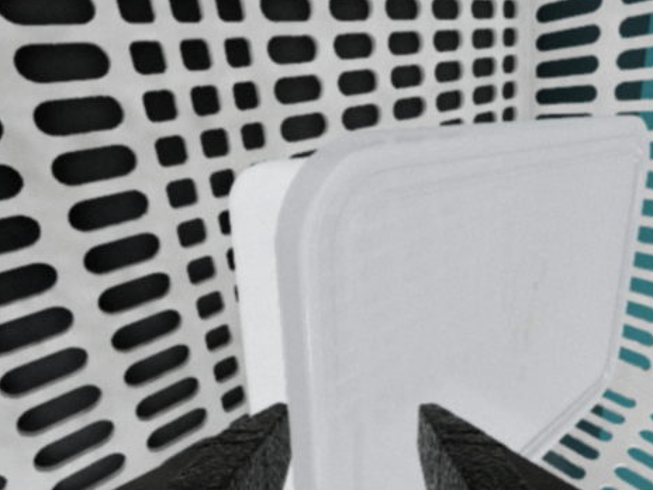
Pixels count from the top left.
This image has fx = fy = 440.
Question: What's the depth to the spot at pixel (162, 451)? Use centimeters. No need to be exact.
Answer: Approx. 17cm.

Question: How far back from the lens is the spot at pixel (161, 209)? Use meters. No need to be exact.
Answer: Approx. 0.15m.

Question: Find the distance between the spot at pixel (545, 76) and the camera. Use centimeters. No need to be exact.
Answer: Approx. 26cm.

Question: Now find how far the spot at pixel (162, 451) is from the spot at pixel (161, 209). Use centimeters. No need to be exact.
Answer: Approx. 9cm.

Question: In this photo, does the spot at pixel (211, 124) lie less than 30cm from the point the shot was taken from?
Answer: Yes.

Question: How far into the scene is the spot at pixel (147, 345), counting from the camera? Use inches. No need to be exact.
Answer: Approx. 6in.

